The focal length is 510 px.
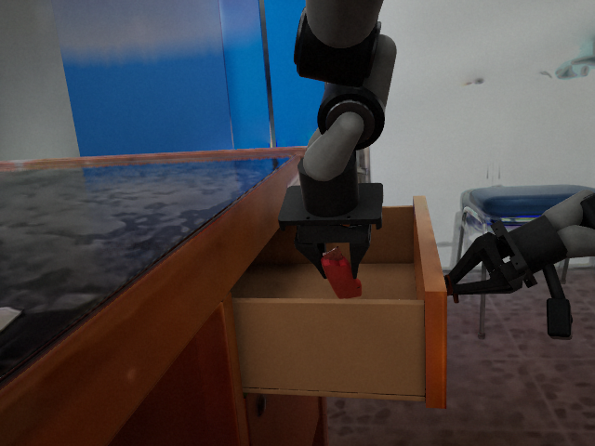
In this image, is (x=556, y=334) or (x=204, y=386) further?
(x=556, y=334)

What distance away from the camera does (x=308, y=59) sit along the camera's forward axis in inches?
15.79

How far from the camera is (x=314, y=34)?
15.03 inches

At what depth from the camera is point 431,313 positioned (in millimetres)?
429

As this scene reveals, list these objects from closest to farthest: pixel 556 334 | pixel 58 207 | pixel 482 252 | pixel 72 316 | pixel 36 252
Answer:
pixel 72 316
pixel 36 252
pixel 58 207
pixel 556 334
pixel 482 252

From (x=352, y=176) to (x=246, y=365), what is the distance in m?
0.21

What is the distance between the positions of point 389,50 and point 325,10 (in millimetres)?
88

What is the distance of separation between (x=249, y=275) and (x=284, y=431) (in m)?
0.24

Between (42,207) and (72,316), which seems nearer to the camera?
(72,316)

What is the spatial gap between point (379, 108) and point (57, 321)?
29.4 cm

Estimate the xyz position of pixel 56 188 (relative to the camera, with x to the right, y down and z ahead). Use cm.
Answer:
(-29.7, -4.3, 62.5)

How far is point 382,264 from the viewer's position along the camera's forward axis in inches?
30.99

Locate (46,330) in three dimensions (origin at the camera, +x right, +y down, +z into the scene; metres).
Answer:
(-0.117, 0.050, 0.235)

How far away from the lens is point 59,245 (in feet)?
1.22

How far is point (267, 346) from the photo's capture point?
47.2cm

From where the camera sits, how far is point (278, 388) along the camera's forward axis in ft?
1.58

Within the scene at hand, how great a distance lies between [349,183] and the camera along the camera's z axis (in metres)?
0.48
